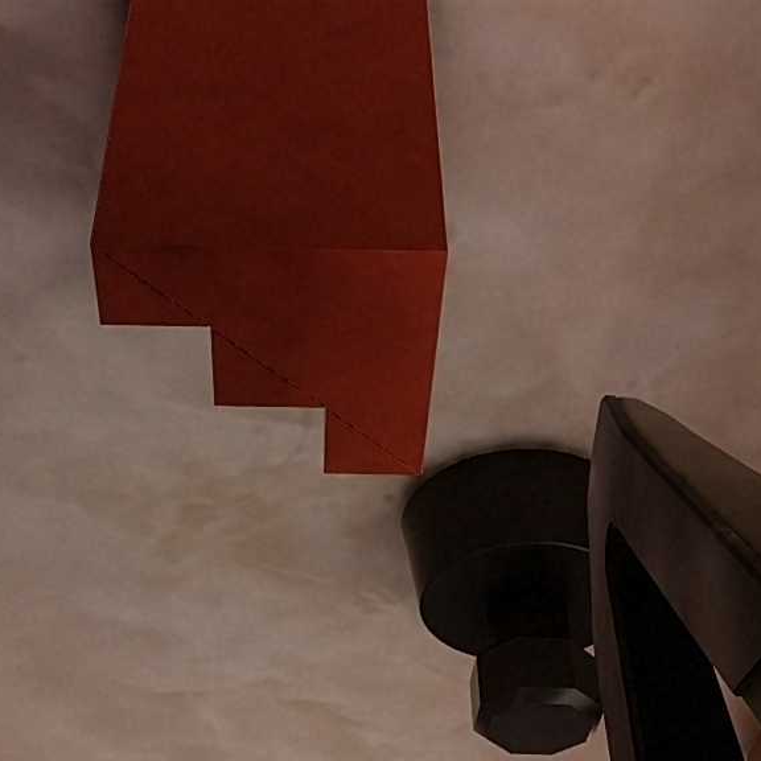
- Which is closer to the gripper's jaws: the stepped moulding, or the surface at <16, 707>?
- the stepped moulding
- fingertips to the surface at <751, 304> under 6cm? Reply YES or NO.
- NO
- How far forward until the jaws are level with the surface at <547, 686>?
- ~6.3cm
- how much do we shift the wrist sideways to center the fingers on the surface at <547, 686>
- 4.4cm right
